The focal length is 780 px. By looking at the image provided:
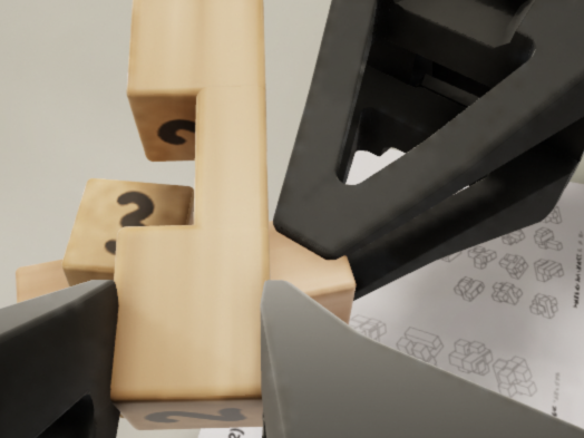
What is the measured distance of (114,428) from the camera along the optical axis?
0.290 ft

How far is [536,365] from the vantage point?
0.34 meters

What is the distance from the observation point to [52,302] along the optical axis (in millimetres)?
71

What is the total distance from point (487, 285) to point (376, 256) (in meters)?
0.20

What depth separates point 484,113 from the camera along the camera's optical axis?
15.7 centimetres

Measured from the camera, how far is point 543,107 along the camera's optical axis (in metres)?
0.16

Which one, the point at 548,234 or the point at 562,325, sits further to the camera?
the point at 548,234

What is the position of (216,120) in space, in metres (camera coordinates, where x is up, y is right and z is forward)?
(0.013, -0.010, 0.102)

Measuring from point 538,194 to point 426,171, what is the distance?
49 mm

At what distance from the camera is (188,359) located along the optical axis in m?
0.09

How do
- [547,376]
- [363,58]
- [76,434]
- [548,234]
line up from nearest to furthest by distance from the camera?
[76,434], [363,58], [547,376], [548,234]

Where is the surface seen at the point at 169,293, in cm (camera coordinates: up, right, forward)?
(-0.9, -1.4, 9.2)

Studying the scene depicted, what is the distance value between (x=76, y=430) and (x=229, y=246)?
28 millimetres

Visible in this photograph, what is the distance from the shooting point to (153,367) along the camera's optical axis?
88mm

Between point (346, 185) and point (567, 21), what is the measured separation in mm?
57

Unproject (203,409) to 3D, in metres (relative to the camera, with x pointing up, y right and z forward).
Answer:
(-0.022, -0.010, 0.092)

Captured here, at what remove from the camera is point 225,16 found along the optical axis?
0.11 m

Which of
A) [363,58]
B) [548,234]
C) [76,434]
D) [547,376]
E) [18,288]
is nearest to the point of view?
[76,434]

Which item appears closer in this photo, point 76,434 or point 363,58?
point 76,434

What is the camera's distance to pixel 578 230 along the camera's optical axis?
379 mm

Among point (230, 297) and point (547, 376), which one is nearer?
point (230, 297)

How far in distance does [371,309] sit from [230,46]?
10.06 inches

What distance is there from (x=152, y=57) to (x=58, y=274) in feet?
0.19
